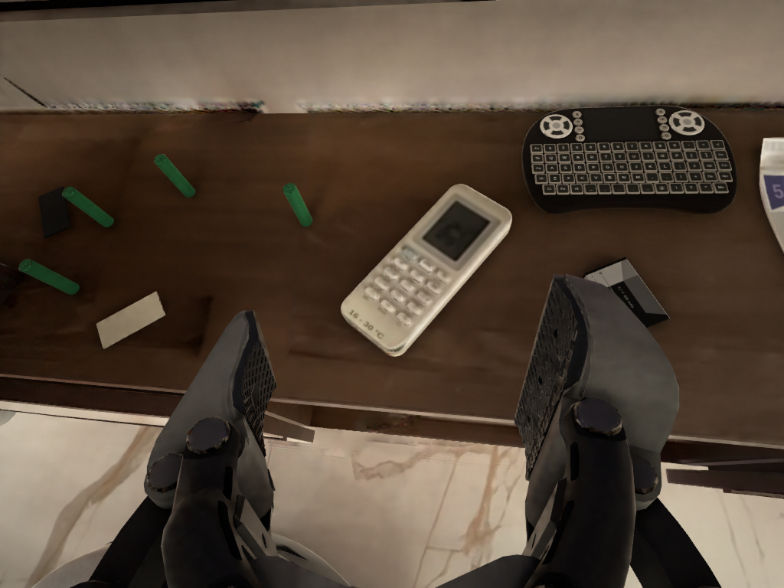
lens-to-black remote battery cover at [57, 218] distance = 15 inches
the black remote battery cover at [57, 218] offset from gripper (L/R) = left 12 inches
the black mini keyboard remote at [583, 166] left or right of hand = right
